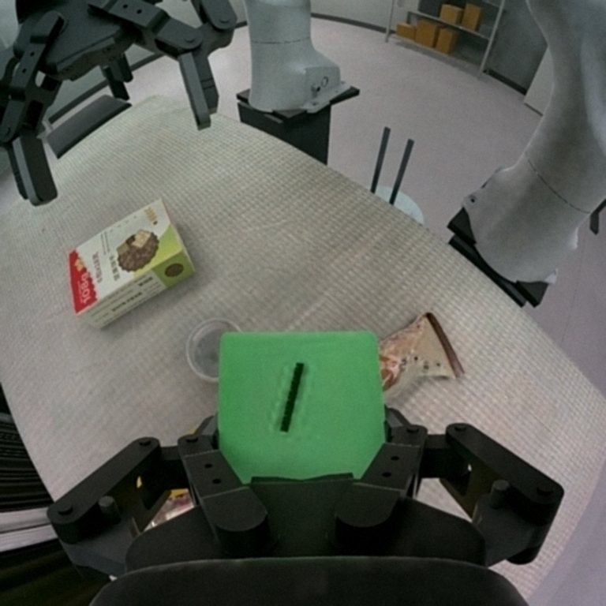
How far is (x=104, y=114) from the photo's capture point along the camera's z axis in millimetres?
985

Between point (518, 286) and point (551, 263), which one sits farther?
point (518, 286)

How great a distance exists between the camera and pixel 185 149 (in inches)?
17.59

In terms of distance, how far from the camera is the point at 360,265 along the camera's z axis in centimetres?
34.4

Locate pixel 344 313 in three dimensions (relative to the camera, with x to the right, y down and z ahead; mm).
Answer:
(45, 12, 319)

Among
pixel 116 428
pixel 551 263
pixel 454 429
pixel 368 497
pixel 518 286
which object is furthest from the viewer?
pixel 518 286

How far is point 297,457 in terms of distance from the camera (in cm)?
10.8

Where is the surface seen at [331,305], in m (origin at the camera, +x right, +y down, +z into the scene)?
(0.031, 0.003, 0.323)

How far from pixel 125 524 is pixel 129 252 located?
308mm

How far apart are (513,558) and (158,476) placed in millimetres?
121

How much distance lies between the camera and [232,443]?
0.110 m

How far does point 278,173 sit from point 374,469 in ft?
1.370

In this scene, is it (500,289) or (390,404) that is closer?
(390,404)

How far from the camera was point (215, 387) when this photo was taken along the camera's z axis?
0.287 m

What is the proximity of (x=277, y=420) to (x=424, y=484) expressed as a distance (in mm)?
227

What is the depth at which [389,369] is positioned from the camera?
25.9 centimetres

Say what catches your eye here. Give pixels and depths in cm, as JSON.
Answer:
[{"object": "cookie box", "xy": [110, 282], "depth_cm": 28.1}]

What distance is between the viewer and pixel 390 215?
37.6 cm
